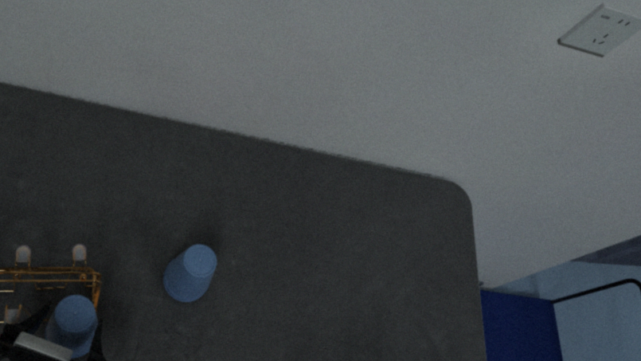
need distance the gold cup rack at column 10, row 315 to the spot at column 470, row 3
A) 0.369 m B) 0.805 m
B
The gold cup rack at column 10, row 315 — depth?
A) 1.887 m B) 0.743 m C) 0.466 m D) 1.184 m
B
The blue cup at column 192, row 262 — depth?
A) 1.722 m B) 3.298 m C) 6.315 m D) 0.899 m
D
Which of the spot at column 134, row 38 and the spot at column 365, row 135 is the camera farther from?
A) the spot at column 134, row 38 B) the spot at column 365, row 135
B
